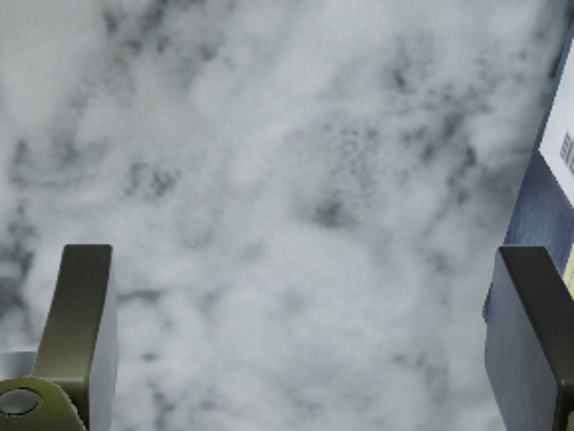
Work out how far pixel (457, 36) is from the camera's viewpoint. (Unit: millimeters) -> Pixel (457, 36) sits about 340 mm away.
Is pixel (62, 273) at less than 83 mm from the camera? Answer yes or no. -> No
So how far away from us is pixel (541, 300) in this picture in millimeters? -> Estimated at 169 mm.
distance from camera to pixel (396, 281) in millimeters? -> Roughly 372 mm.
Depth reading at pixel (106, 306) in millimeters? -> 168 mm or so.
